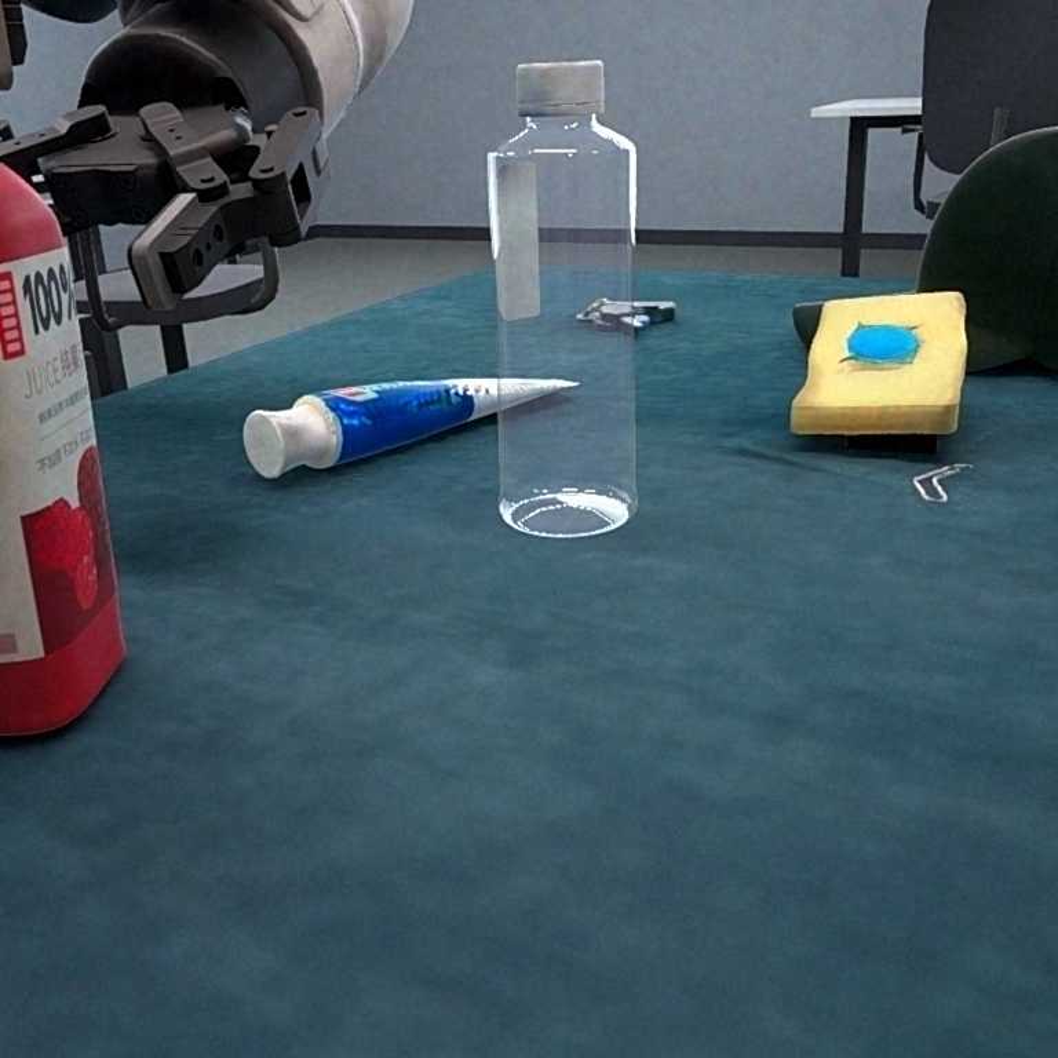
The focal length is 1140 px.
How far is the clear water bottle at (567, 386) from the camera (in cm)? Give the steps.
Actual span ≈ 15.6 cm
Edges: (559, 117), (573, 537)
Span in pixels = √((573 − 559)² + (537 − 117)²) = 420 px
Distance from the camera = focal length × actual span ÷ span in pixels = 1140 × 15.6 ÷ 420 = 42.3 cm
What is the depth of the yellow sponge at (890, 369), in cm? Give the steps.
Actual span ≈ 7.7 cm
Edges: (808, 365), (964, 374)
Span in pixels = √((964 − 808)² + (374 − 365)²) = 156 px
Distance from the camera = focal length × actual span ÷ span in pixels = 1140 × 7.7 ÷ 156 = 56.3 cm
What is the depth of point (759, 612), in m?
0.386
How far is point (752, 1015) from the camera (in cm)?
22.3
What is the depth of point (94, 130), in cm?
40.3
